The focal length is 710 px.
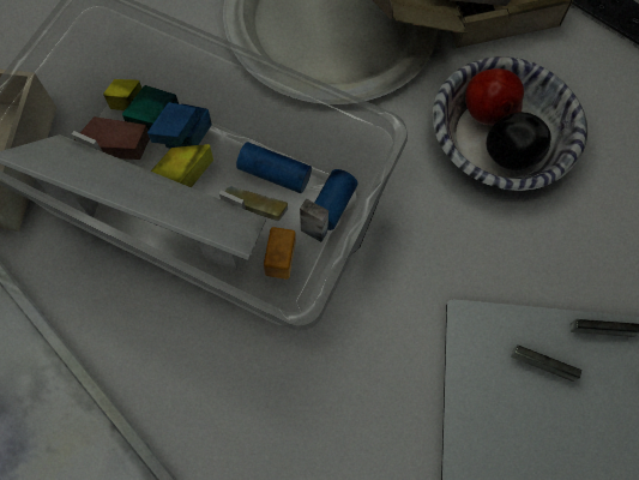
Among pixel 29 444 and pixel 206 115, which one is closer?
pixel 29 444

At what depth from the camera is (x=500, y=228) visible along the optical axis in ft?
2.287

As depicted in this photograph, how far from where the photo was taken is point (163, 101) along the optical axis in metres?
0.707

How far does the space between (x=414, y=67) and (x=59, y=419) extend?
487 millimetres

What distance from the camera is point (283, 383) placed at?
636mm

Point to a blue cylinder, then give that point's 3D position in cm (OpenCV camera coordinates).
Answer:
[342, 189], at (2.2, -4.9, 67.6)

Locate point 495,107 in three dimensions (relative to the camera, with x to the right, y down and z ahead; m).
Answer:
(0.172, -0.129, 0.692)

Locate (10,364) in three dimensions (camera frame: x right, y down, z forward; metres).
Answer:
(-0.275, 0.110, 0.628)

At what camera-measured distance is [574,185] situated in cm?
71.7

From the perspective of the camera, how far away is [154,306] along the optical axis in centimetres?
66.0

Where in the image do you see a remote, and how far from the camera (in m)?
(631, 16), 0.788 m

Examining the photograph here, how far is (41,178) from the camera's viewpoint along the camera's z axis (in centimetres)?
56.6

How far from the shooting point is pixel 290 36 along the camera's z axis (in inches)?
30.54

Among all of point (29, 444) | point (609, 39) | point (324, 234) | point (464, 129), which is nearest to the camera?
point (29, 444)

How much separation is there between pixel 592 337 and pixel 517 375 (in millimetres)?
81

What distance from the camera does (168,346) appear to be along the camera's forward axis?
64.6cm

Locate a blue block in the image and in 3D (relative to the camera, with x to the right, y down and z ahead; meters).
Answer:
[167,127], at (-0.145, -0.107, 0.675)

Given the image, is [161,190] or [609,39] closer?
[161,190]

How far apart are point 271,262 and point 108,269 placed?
0.526ft

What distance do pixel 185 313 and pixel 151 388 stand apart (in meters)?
0.073
